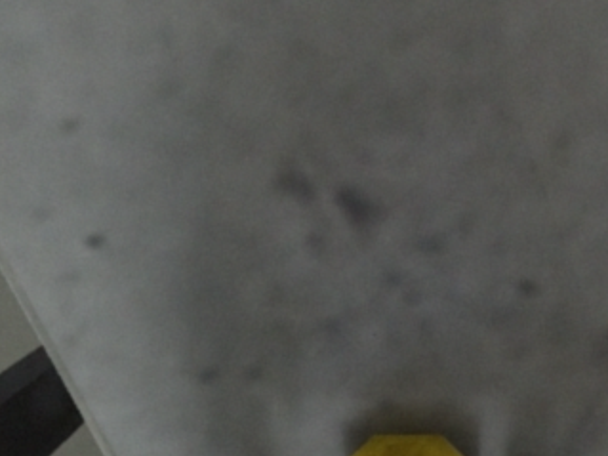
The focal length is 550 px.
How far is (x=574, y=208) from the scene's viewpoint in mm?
87

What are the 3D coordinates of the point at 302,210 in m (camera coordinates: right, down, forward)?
(0.001, -0.003, 0.097)

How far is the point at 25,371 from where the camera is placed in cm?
46.3

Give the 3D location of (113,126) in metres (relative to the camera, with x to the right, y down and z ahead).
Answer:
(-0.031, -0.018, 0.101)

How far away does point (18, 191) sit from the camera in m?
0.11

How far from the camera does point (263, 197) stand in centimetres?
9.8

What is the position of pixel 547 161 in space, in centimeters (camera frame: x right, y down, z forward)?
(4.2, -1.1, 8.6)

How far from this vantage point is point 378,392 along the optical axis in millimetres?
103

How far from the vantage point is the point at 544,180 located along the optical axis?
8.7cm

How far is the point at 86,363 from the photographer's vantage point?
0.11 m

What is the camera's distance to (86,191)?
105 mm

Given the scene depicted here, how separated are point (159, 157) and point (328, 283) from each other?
0.120 ft

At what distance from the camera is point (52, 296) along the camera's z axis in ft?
0.37
